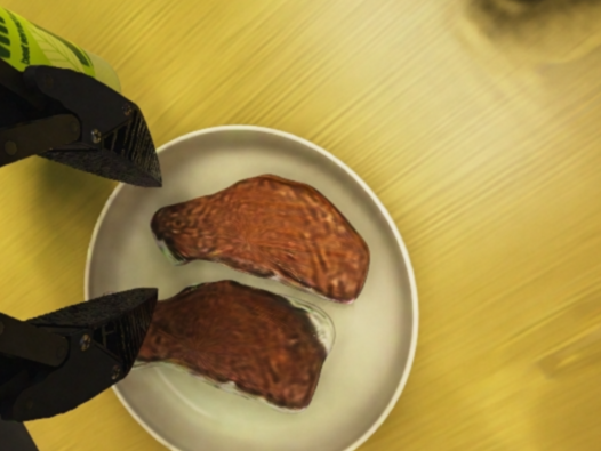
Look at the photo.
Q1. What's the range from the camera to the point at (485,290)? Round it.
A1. Approximately 22 cm.

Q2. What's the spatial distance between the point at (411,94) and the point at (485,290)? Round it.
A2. Approximately 12 cm.

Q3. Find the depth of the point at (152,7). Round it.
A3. Approximately 25 cm.

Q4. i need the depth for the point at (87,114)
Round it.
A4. Approximately 11 cm.

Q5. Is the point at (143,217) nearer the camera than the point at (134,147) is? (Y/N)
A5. N.

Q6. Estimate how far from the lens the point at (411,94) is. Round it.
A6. Approximately 22 cm.

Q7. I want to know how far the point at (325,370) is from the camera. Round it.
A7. Approximately 24 cm.

